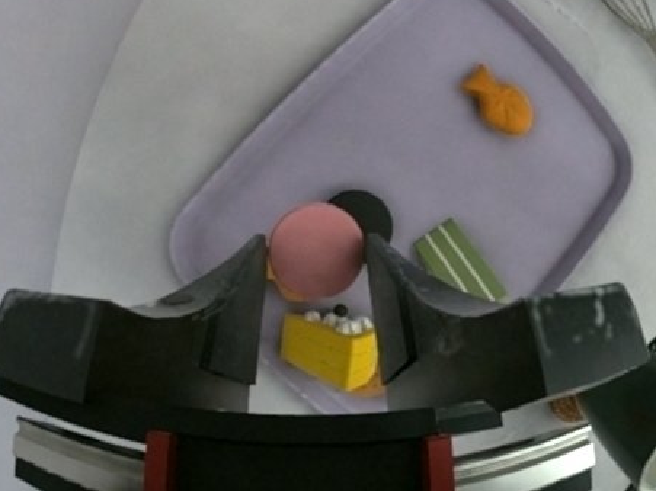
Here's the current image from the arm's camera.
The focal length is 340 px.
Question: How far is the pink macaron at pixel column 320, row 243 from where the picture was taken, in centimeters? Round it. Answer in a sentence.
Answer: Along the camera's viewing axis, the pink macaron at pixel column 320, row 243 is 15 centimeters out.

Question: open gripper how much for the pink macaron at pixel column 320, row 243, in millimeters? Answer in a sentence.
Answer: Side to side, the width of the pink macaron at pixel column 320, row 243 is about 44 millimeters.

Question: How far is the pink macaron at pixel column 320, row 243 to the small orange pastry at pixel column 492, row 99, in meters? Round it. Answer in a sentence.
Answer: Going straight from the pink macaron at pixel column 320, row 243 to the small orange pastry at pixel column 492, row 99 covers 0.15 meters.

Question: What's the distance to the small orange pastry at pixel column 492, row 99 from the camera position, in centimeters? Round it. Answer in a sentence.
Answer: The camera sees the small orange pastry at pixel column 492, row 99 at a depth of 19 centimeters.

